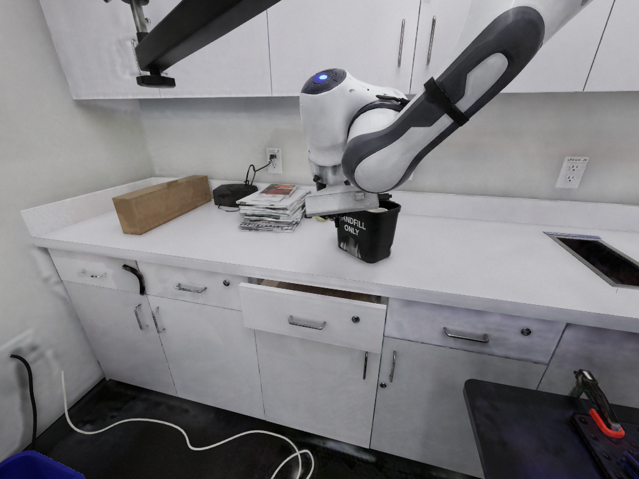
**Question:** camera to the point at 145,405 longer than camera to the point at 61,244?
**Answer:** yes

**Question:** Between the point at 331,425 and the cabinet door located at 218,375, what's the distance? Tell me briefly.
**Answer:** 48.0 centimeters

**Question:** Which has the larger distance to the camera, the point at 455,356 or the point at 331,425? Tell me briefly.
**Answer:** The point at 331,425 is further.

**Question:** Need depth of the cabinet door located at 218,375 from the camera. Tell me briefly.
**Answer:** Somewhere near 109.2 centimeters.

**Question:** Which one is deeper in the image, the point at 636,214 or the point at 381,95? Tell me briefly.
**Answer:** The point at 636,214 sits farther back.

